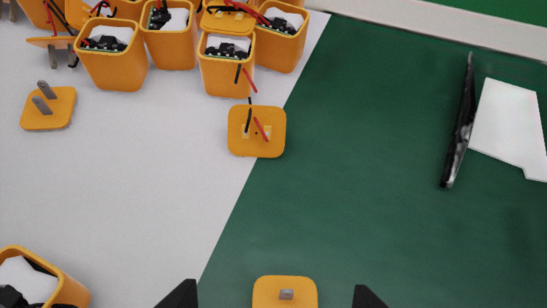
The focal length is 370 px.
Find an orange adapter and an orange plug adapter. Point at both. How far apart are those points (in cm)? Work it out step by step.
Orange adapter: pixel (273, 33), depth: about 23.1 cm
Orange plug adapter: pixel (127, 60), depth: about 22.2 cm
Difference in the image plane: about 9.0 cm
Depth difference = 23.1 - 22.2 = 0.9 cm
Straight-line distance = sqrt(difference in the image plane^2 + depth difference^2) = sqrt(9.0^2 + 0.9^2) = 9.0 cm
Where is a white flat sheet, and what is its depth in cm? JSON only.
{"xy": [509, 135], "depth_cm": 23.5}
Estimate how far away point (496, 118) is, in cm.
24.2
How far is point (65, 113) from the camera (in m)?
0.229
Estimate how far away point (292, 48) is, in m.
0.237
